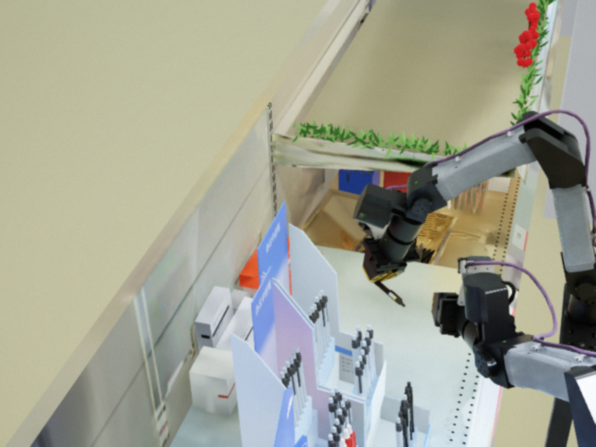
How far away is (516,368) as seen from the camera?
1187 millimetres

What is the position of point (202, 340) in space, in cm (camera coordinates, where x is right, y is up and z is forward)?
(-17.4, -21.2, 158.6)

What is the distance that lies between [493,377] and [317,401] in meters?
0.278

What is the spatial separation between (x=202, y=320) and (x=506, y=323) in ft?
1.832

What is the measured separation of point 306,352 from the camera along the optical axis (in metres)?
1.300

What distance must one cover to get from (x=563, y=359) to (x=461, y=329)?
26.6cm

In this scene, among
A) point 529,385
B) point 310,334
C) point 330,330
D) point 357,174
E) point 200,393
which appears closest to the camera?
point 529,385

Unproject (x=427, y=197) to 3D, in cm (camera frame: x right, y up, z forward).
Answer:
(23.2, 4.6, 156.1)

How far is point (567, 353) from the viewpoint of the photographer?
3.669ft

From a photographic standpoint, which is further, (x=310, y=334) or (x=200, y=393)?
(x=200, y=393)

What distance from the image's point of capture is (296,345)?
4.270 feet

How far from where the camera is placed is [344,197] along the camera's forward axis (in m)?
2.185

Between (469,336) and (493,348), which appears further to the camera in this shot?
(469,336)

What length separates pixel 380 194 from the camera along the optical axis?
161.0cm

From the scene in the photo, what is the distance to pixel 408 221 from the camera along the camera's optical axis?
5.296 ft

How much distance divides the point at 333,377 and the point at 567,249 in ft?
1.674

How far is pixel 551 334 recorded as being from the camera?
1263mm
